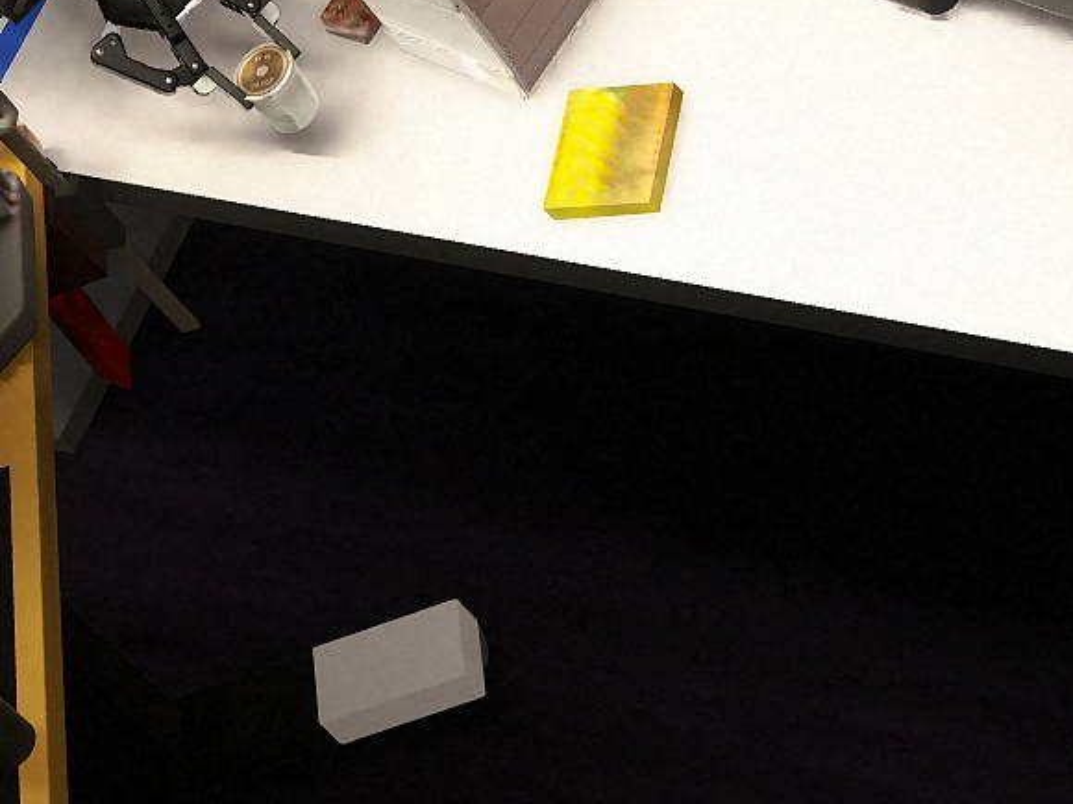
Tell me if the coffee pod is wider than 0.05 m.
nope

